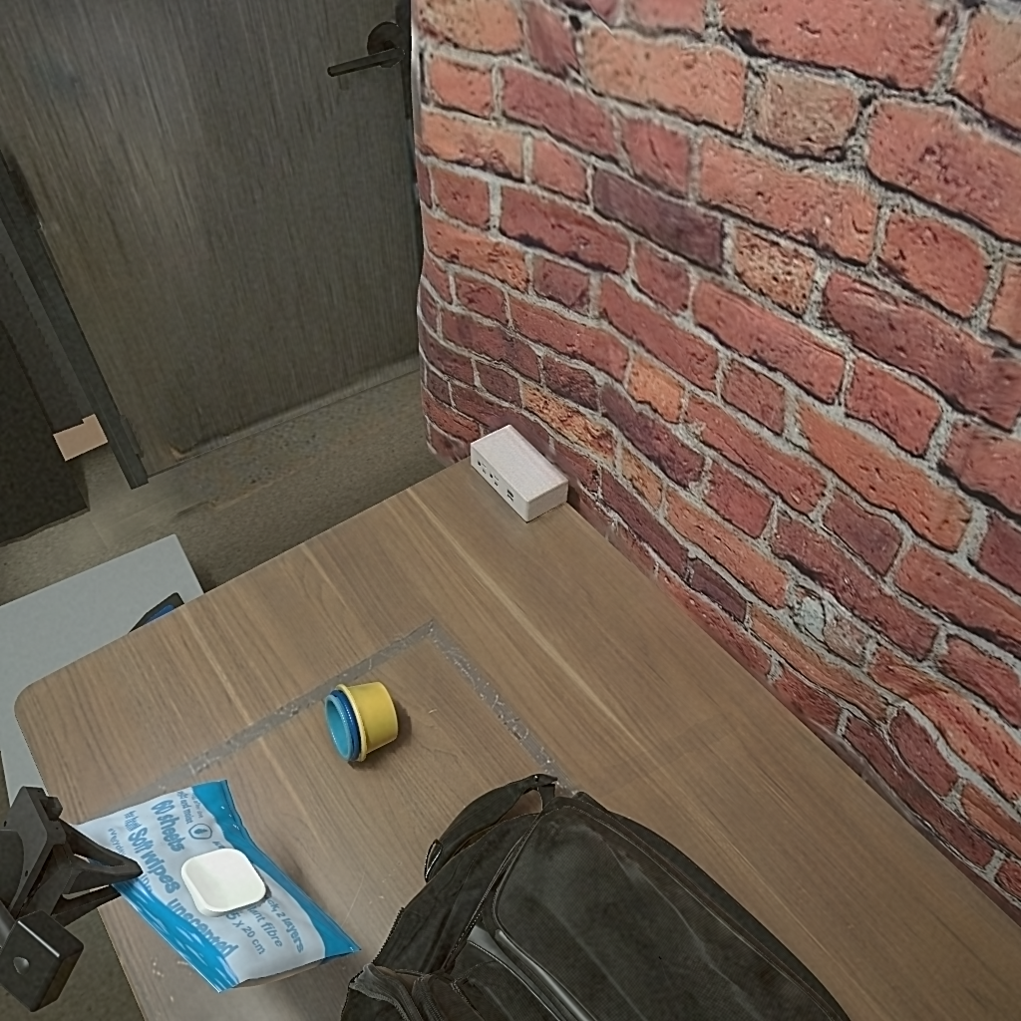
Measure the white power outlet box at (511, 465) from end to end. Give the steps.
Actual span ≈ 14.6 cm
Edges: (483, 437), (554, 508)
Span in the image = √((554 − 483)² + (508 − 437)²) = 100 px
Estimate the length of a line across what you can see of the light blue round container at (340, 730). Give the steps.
Actual span ≈ 7.4 cm
Edges: (329, 695), (350, 759)
Span in the image = √((350 − 329)² + (759 − 695)²) = 67 px
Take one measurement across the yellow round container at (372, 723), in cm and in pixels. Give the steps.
Actual span ≈ 7.1 cm
Edges: (360, 685), (379, 746)
Span in the image = √((379 − 360)² + (746 − 685)²) = 64 px
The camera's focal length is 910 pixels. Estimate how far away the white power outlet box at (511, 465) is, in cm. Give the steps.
Distance = focal length × actual span / span in the image = 910 × 14.6 / 100 = 132.9 cm
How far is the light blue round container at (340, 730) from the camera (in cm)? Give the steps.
Distance = focal length × actual span / span in the image = 910 × 7.4 / 67 = 100.5 cm
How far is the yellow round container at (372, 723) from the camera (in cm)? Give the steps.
Distance = focal length × actual span / span in the image = 910 × 7.1 / 64 = 101.0 cm
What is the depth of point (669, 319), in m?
0.960
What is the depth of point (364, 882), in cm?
94.9
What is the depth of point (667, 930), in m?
0.744
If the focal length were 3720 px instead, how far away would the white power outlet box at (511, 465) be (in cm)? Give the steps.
Distance = focal length × actual span / span in the image = 3720 × 14.6 / 100 = 543.1 cm
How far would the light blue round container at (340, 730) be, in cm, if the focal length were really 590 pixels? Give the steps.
Distance = focal length × actual span / span in the image = 590 × 7.4 / 67 = 65.2 cm
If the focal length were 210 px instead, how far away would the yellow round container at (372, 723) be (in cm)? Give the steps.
Distance = focal length × actual span / span in the image = 210 × 7.1 / 64 = 23.3 cm
